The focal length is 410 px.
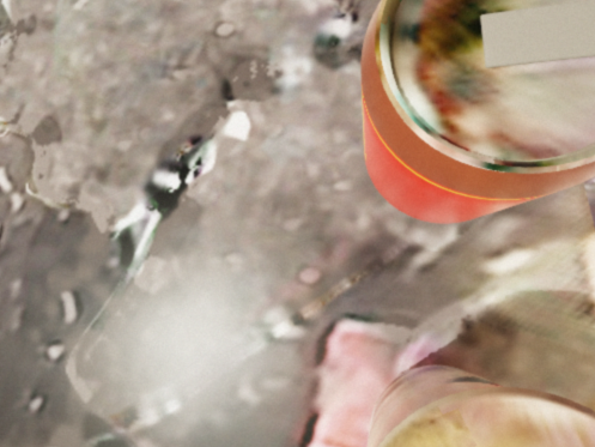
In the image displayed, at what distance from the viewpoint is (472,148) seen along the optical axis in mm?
88

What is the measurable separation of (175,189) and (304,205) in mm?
66

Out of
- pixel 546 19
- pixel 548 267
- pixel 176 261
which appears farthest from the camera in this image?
pixel 176 261

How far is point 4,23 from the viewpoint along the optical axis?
0.230 metres

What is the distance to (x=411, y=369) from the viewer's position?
176 millimetres

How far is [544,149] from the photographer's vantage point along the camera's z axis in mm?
85

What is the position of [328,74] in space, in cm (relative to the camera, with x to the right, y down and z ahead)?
(1.5, -7.2, 19.5)

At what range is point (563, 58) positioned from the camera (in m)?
0.084

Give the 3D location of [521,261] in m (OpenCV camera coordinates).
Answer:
(0.092, 0.015, 0.176)

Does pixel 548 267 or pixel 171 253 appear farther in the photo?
pixel 171 253

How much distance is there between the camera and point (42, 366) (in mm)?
209

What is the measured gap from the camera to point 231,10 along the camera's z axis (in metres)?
0.206

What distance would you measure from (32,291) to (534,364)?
239mm

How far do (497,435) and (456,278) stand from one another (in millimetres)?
93

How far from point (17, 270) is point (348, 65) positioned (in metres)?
0.203

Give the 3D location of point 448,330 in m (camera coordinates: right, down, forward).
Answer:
(0.063, 0.044, 0.179)

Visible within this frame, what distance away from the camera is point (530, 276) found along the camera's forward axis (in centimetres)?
17.5

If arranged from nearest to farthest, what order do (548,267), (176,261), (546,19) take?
(546,19) → (548,267) → (176,261)

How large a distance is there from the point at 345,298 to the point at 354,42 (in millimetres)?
121

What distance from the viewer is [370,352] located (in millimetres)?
183

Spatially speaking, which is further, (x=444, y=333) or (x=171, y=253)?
(x=171, y=253)

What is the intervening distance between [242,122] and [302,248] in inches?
2.71

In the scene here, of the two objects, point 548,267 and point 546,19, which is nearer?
point 546,19
